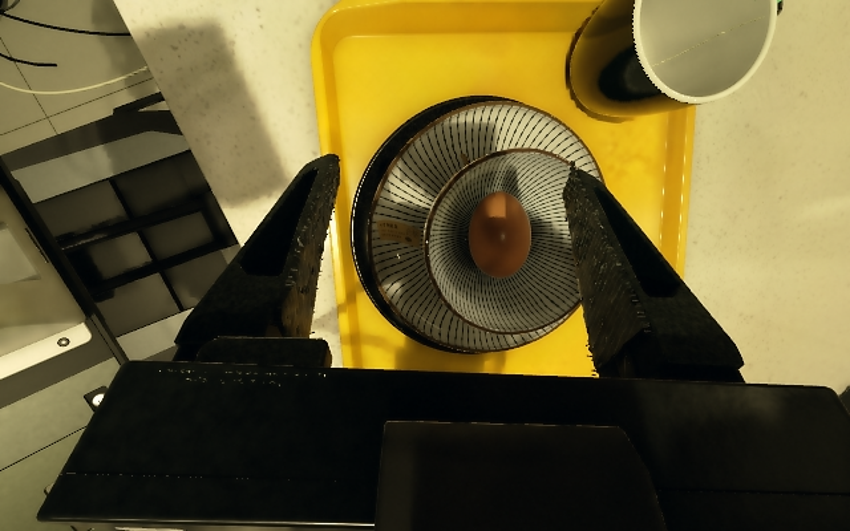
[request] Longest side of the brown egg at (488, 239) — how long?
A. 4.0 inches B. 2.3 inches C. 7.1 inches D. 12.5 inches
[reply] B
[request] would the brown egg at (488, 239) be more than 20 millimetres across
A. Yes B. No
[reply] A
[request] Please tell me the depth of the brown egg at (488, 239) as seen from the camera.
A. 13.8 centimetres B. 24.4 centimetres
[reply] B
